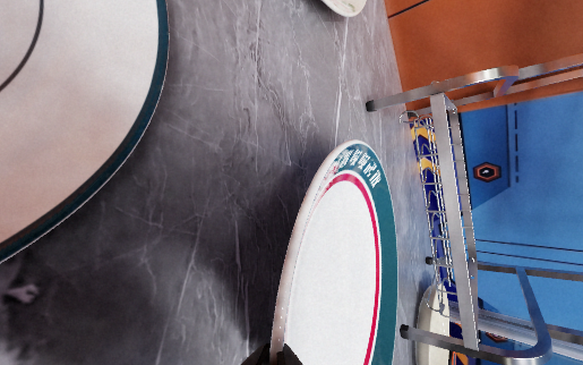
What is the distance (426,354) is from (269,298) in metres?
0.379

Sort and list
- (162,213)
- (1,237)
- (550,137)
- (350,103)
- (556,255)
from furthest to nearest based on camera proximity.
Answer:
1. (556,255)
2. (550,137)
3. (350,103)
4. (162,213)
5. (1,237)

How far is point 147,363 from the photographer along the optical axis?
115 mm

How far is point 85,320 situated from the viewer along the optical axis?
0.097 metres

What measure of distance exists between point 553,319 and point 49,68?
3.111 ft

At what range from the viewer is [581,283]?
525 mm

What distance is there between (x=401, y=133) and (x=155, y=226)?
42.5cm

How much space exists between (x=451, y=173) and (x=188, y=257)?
0.273m

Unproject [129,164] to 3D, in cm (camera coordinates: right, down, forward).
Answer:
(-7.5, -0.9, 10.8)

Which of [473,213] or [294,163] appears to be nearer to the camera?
[294,163]

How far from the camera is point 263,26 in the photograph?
0.566ft

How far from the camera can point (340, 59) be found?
261 millimetres

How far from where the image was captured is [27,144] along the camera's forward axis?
2.92 inches

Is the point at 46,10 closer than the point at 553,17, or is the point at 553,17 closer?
the point at 46,10

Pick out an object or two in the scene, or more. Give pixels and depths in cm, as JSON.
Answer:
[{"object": "silver dish rack", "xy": [509, 75], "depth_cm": 24.4}]

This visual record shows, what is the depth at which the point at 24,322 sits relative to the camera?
0.084m

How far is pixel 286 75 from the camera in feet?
0.631

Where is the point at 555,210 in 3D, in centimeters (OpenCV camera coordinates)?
(49.6, 5.0, 47.1)
